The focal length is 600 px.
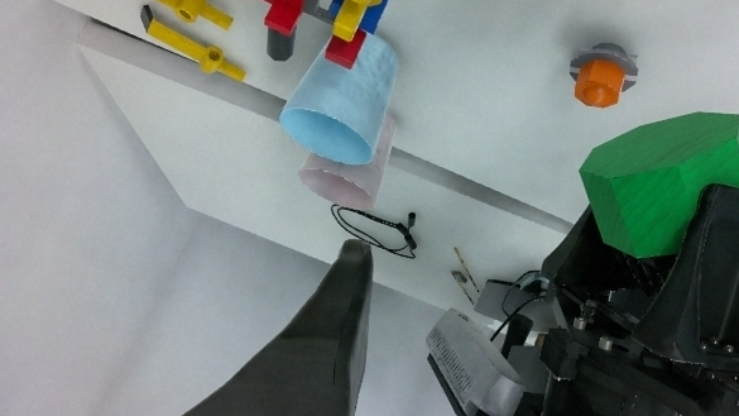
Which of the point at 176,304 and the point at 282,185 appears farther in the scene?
the point at 176,304

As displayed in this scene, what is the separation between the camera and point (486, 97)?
1.557 feet

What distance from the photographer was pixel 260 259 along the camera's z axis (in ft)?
4.516

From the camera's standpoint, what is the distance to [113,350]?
1.191m

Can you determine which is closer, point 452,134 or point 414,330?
point 452,134

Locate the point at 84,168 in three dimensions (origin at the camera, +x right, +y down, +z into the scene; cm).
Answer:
(-38.7, -5.3, 82.1)

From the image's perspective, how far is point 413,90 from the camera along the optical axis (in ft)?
1.658

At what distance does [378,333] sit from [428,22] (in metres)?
1.016

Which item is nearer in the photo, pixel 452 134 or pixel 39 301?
pixel 452 134

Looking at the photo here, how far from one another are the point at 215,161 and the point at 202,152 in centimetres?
2.4

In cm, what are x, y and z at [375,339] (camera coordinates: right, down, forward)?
(1.4, 29.4, 134.3)

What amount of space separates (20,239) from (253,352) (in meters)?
0.657

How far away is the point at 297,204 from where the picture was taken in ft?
3.082

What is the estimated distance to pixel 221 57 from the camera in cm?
56.6

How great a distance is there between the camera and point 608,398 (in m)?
0.267

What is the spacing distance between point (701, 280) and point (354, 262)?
198 mm

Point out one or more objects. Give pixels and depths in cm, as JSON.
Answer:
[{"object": "orange faceted knob", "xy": [613, 76], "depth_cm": 35.8}, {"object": "green octagonal block", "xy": [663, 191], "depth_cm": 24.8}, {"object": "grey wire basket", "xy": [282, 6], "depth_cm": 34.1}, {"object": "blue cup", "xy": [334, 104], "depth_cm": 41.6}]

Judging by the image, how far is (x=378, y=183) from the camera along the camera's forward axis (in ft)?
1.752
